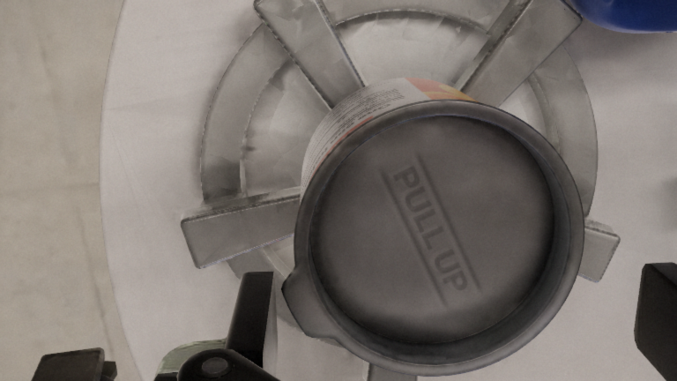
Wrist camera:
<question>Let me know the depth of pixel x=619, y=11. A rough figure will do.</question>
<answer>18 cm, roughly.</answer>
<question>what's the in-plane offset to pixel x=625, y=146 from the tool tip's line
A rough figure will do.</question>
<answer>I'd say 7 cm right and 2 cm up.</answer>
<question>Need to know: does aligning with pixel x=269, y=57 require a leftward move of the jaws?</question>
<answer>yes</answer>
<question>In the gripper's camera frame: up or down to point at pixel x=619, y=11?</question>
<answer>It has to go up to point at pixel x=619, y=11.</answer>
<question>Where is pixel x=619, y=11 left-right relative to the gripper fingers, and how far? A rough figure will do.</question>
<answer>5 cm right, approximately.</answer>
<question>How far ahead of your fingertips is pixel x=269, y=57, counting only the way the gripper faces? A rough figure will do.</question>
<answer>Still 6 cm.</answer>
